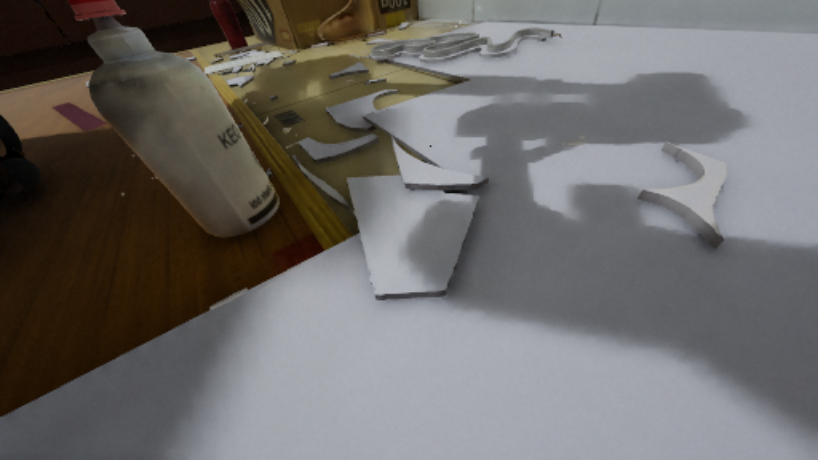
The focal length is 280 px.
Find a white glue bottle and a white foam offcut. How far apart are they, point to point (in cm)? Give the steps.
White glue bottle: at (154, 101), depth ≈ 13.2 cm
White foam offcut: at (422, 238), depth ≈ 14.9 cm
Difference in the image plane ≈ 14.4 cm
Depth difference = 14.9 - 13.2 = 1.7 cm
Distance = sqrt(difference in the image plane^2 + depth difference^2) = sqrt(14.4^2 + 1.7^2) = 14.5 cm
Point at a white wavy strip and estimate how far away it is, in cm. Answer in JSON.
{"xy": [430, 47], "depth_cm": 45.8}
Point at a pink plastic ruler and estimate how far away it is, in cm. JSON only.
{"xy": [82, 120], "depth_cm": 45.8}
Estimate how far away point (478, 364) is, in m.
0.10
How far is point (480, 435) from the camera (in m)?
0.09
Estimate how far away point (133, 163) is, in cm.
30.5
